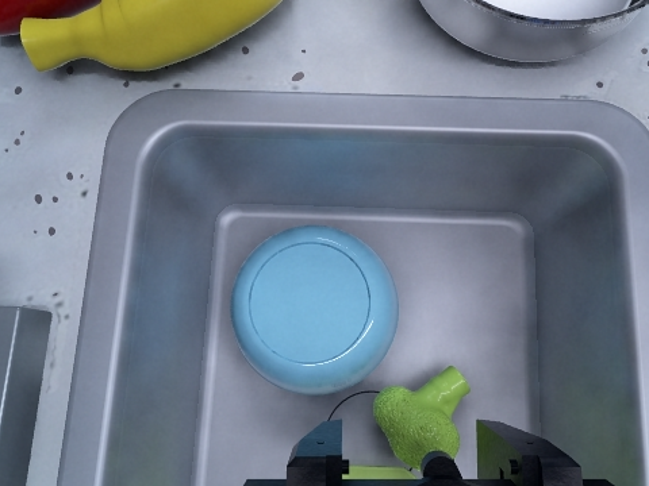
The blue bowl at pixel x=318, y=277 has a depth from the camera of 22.3 centimetres.
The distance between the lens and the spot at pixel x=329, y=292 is 22.2 centimetres.
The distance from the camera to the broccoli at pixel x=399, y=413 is 21.6 centimetres.
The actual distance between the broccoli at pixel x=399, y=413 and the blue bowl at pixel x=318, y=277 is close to 6.3 centimetres.
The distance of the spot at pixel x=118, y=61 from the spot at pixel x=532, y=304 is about 19.2 centimetres.
